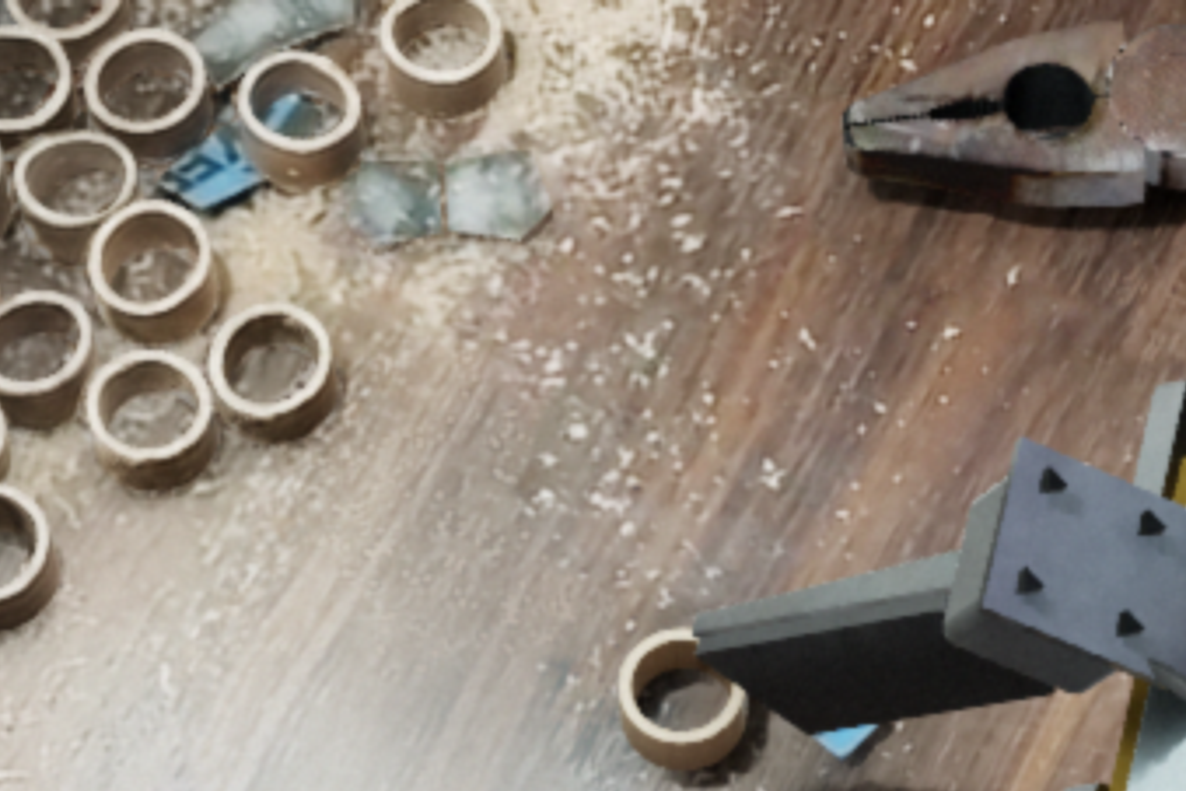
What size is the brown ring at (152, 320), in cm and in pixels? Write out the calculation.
Physical size ≈ 2.4 cm
Edges: (137, 203), (168, 342)
Size in pixels = √((168 - 137)² + (342 - 203)²) = 142 px
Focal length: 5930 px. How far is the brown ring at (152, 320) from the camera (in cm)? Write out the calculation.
Distance from the camera = focal length × physical size / size in pixels = 5930 × 2.4 / 142 = 100.2 cm
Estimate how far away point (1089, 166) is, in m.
0.986
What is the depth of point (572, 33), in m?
1.020
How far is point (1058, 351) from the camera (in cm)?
99.4
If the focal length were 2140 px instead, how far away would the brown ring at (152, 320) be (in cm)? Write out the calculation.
Distance from the camera = focal length × physical size / size in pixels = 2140 × 2.4 / 142 = 36.2 cm
